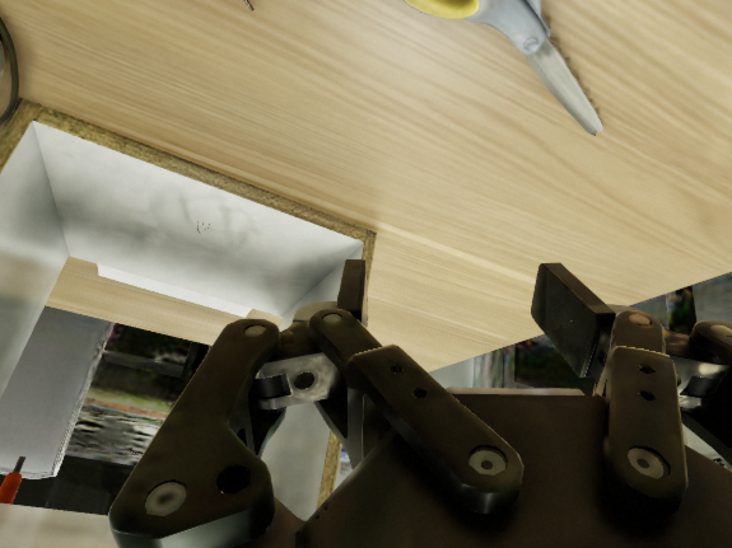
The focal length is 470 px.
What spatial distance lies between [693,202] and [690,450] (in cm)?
35.3

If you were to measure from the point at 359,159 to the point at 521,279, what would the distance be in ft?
0.810

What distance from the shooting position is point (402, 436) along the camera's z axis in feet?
0.279

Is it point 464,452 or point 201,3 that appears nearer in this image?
point 464,452

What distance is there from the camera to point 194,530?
0.069m

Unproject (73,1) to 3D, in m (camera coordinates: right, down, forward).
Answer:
(-0.176, -0.164, 0.293)

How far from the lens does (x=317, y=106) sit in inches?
13.28

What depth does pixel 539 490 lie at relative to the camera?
3.01 inches

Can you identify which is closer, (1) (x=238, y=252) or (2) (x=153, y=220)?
(2) (x=153, y=220)

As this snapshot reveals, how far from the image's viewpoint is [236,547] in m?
0.074

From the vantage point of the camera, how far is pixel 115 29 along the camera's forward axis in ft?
1.006

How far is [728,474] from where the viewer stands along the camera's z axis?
3.16 inches

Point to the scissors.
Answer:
(502, 6)

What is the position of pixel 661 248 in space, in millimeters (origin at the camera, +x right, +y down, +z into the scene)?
(270, -23, 427)

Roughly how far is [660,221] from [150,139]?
0.432 m

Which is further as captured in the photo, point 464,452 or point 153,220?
point 153,220

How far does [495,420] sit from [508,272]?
44.4cm

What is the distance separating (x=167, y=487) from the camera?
74mm
